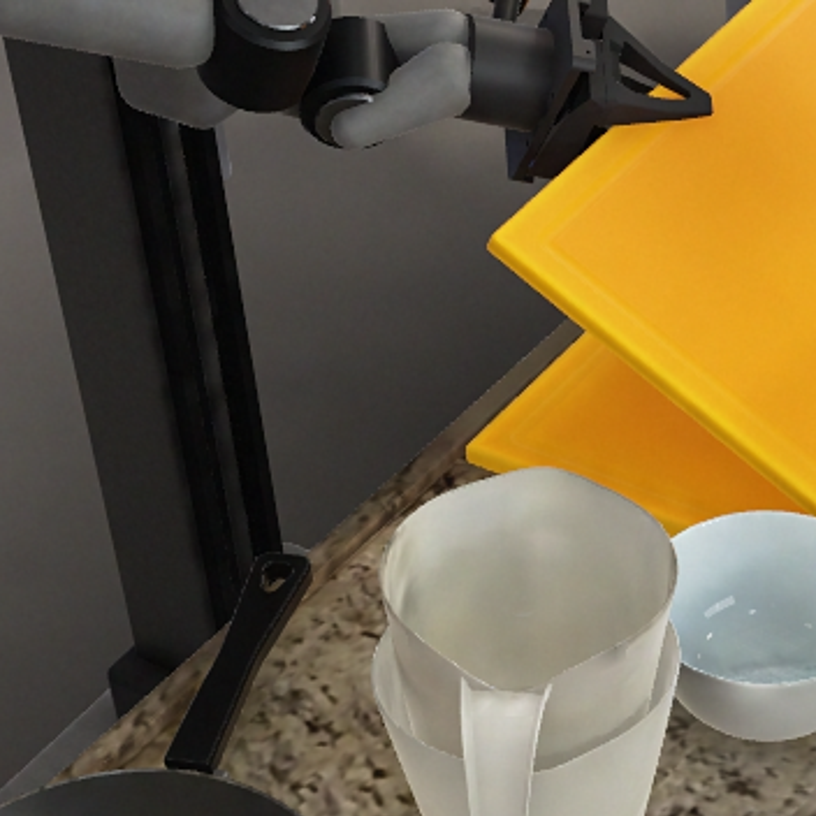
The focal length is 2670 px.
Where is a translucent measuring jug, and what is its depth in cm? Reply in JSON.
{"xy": [469, 566], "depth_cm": 126.7}
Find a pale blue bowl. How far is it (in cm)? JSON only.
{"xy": [745, 610], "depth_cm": 136.6}
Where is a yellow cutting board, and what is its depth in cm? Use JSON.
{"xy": [749, 272], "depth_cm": 142.8}
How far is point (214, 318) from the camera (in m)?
2.130
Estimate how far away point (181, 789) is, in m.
1.293
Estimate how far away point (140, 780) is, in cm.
129.5
